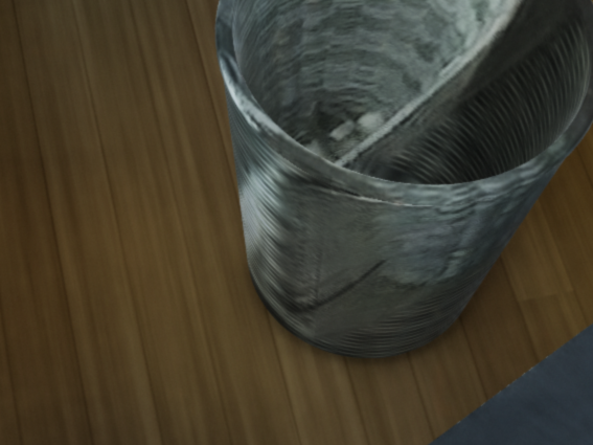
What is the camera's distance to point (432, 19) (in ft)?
3.493

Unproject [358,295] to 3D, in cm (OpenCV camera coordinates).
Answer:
(4.8, 5.7, 100.4)

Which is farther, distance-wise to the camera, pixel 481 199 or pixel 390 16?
pixel 390 16

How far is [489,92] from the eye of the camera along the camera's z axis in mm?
1081

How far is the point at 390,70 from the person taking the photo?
1.124 metres

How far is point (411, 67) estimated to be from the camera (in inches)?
43.95

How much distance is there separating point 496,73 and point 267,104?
0.192m

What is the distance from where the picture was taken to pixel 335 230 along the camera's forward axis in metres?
0.913

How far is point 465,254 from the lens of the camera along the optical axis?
95.1cm

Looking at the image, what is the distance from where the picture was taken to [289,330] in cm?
114.0

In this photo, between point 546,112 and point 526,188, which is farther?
point 546,112

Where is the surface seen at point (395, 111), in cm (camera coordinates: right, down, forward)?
(9.0, -10.1, 116.6)

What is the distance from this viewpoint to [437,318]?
1.081m

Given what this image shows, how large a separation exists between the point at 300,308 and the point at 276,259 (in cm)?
6.9

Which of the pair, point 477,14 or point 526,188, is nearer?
point 526,188

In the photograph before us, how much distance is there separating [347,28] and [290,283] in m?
0.219

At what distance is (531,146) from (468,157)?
0.415 feet

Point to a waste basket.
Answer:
(380, 106)
